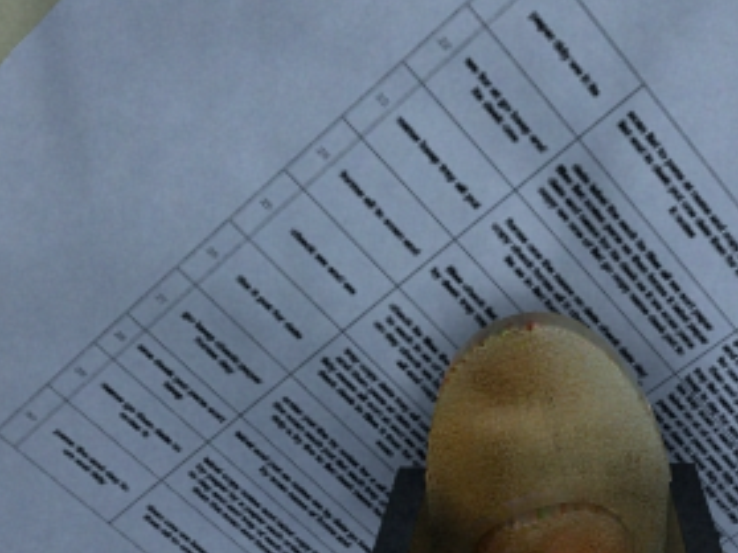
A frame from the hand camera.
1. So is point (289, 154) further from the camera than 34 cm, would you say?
No.
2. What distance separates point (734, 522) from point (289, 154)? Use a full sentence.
The real-world distance between point (734, 522) and point (289, 154) is approximately 12.7 cm.
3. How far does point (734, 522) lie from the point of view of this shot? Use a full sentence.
From where the picture was taken, point (734, 522) is about 14.9 cm away.
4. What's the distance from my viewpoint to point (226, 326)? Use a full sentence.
Point (226, 326) has a depth from the camera of 16.1 cm.
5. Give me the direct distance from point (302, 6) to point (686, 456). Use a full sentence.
Point (302, 6) and point (686, 456) sit about 12.2 cm from each other.
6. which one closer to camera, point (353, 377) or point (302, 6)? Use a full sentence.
Weighing point (353, 377) against point (302, 6) for camera distance, the nearer is point (302, 6).
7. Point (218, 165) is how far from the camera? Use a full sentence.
Measured from the camera, point (218, 165) is 14.8 cm away.
